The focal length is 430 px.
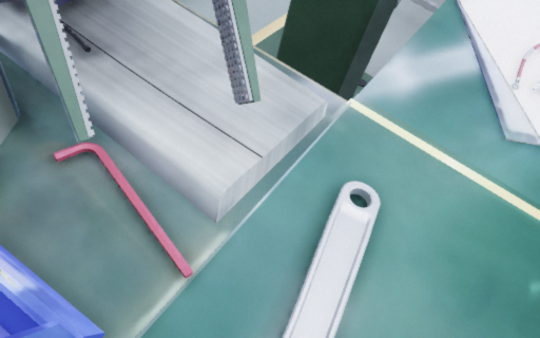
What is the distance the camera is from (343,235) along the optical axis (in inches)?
11.12

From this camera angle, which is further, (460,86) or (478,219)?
(460,86)

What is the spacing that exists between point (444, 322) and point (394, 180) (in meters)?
0.110

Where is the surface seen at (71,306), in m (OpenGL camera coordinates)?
(-0.092, -0.063, -0.197)

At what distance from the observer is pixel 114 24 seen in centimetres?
34.9

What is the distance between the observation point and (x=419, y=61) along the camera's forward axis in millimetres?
441

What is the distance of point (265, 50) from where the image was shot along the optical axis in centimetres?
118.8

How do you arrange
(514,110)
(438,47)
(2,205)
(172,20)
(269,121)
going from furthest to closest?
(438,47), (514,110), (172,20), (269,121), (2,205)

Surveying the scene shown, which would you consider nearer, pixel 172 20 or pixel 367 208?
pixel 367 208

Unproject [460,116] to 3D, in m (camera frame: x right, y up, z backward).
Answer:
(0.178, 0.049, -0.399)

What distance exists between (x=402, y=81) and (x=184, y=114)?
0.225 meters

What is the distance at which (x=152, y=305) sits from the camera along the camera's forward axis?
24.2cm

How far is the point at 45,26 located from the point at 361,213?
0.215 meters

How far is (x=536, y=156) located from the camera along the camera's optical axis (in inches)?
15.19

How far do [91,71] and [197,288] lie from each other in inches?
6.86

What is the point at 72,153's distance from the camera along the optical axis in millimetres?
287

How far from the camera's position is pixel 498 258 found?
30.9cm
